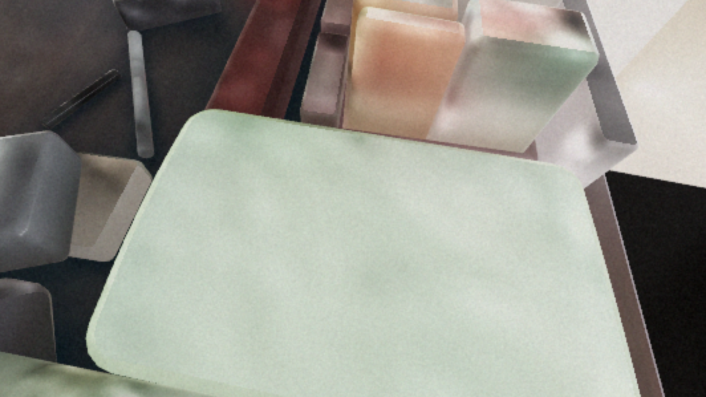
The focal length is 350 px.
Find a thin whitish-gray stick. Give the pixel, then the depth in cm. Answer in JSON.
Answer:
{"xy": [143, 121], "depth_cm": 16.0}

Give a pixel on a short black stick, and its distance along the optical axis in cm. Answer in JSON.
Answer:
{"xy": [105, 79], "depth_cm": 17.3}

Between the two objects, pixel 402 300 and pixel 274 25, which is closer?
pixel 402 300

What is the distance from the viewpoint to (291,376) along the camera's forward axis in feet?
0.27

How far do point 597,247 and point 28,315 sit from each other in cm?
16.7

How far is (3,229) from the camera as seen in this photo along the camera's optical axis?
10.0 cm

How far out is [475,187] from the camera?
11.3 centimetres

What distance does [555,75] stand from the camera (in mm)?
106

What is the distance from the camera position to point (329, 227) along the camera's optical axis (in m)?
0.10

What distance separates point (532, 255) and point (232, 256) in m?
0.09

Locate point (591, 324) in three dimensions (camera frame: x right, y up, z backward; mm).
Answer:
(64, -34, -93)

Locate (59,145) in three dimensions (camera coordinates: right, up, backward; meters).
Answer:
(-0.104, 0.019, -0.123)

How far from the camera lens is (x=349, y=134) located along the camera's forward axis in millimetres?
120

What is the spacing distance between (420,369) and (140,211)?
88 millimetres

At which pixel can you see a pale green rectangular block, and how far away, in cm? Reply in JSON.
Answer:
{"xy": [315, 280], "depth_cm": 9.4}

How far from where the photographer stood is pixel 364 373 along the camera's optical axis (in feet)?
0.27

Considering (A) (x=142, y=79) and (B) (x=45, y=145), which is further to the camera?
(A) (x=142, y=79)

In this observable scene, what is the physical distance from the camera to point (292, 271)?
0.09m

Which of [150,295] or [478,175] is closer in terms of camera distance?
[150,295]

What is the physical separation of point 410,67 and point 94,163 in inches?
5.02
